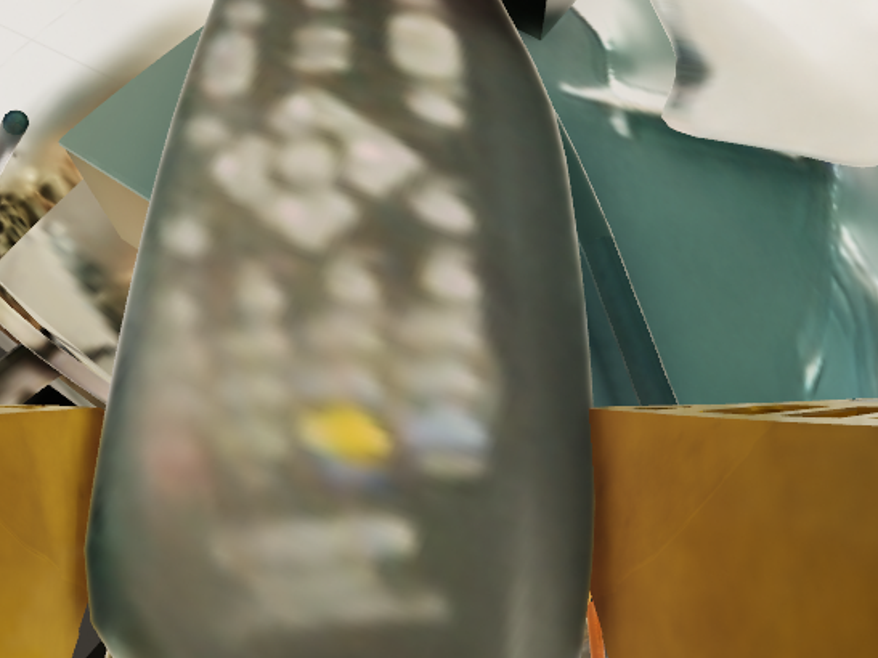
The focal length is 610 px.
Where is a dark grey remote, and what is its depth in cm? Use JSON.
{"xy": [342, 519], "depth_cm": 6.3}
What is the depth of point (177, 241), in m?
0.076
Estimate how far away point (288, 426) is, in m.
0.067
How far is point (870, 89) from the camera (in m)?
0.094
